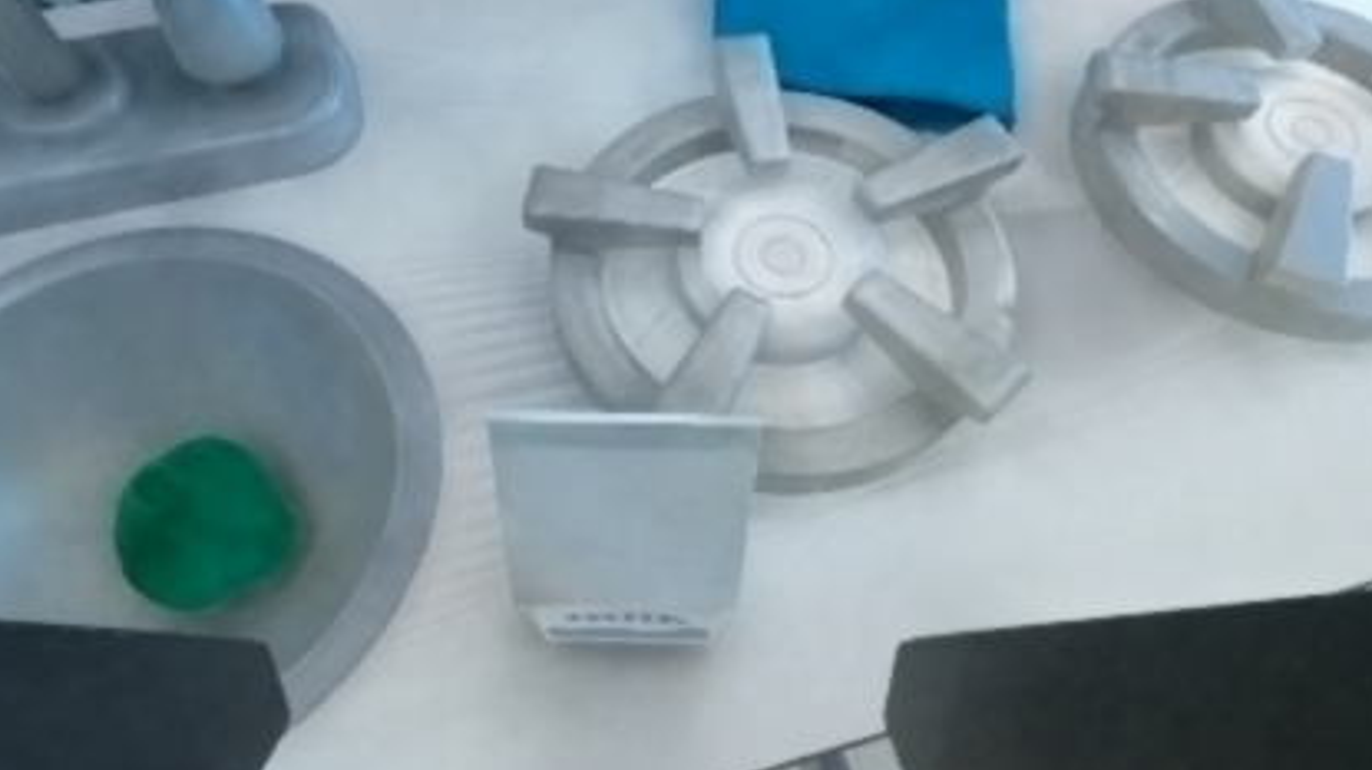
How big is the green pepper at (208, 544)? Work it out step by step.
Physical size ≈ 4.7 cm
Edge pixels: (162, 453), (233, 594)
Size in pixels = √((233 - 162)² + (594 - 453)²) = 158 px
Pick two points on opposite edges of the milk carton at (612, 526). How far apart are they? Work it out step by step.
Physical size ≈ 3.8 cm
Edge pixels: (499, 524), (747, 530)
Size in pixels = √((747 - 499)² + (530 - 524)²) = 248 px
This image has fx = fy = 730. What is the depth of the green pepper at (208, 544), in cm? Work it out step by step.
Distance from the camera = focal length · physical size / size in pixels = 730 · 4.7 / 158 = 21.7 cm
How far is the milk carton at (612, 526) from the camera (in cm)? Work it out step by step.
Distance from the camera = focal length · physical size / size in pixels = 730 · 3.8 / 248 = 11.2 cm
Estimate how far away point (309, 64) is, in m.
0.22
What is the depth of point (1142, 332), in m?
0.21
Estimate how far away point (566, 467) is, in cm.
10.7
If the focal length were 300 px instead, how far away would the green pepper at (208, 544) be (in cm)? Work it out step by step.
Distance from the camera = focal length · physical size / size in pixels = 300 · 4.7 / 158 = 8.9 cm
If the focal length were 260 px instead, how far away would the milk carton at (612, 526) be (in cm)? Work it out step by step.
Distance from the camera = focal length · physical size / size in pixels = 260 · 3.8 / 248 = 4.0 cm
